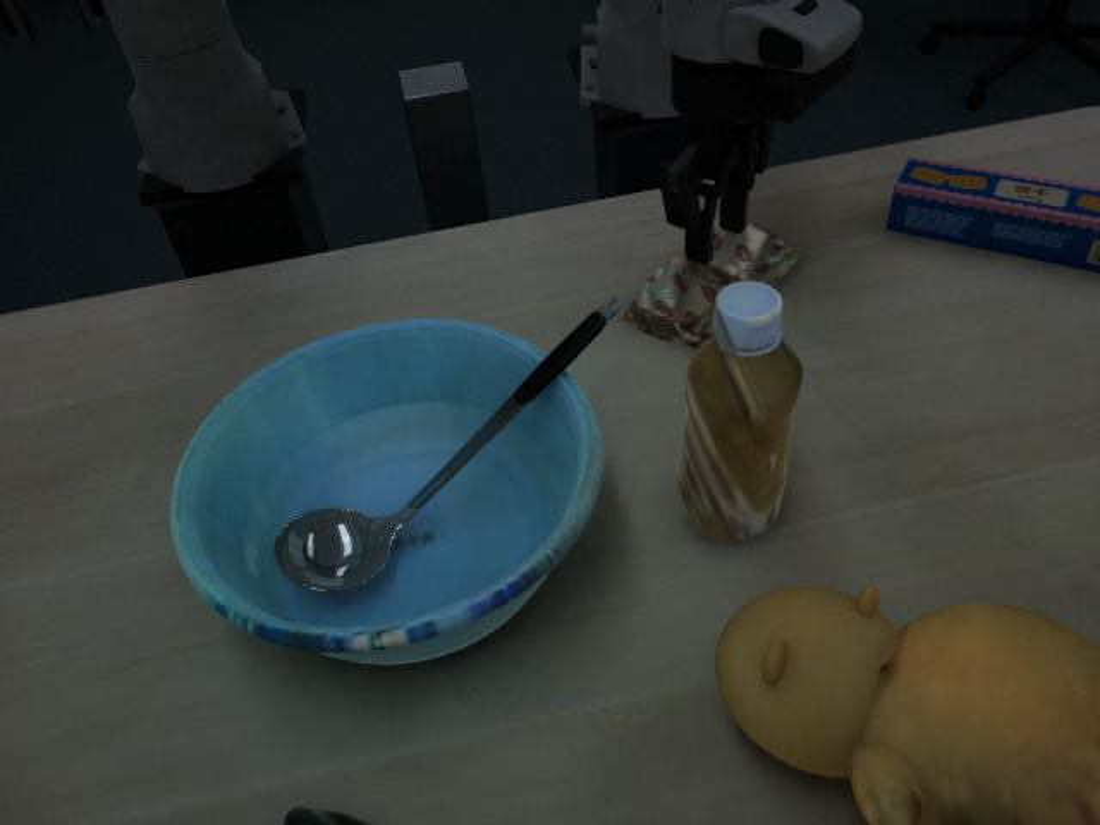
Determine whether the bottle at pixel (738, 428) is wider than 4 inches.
No
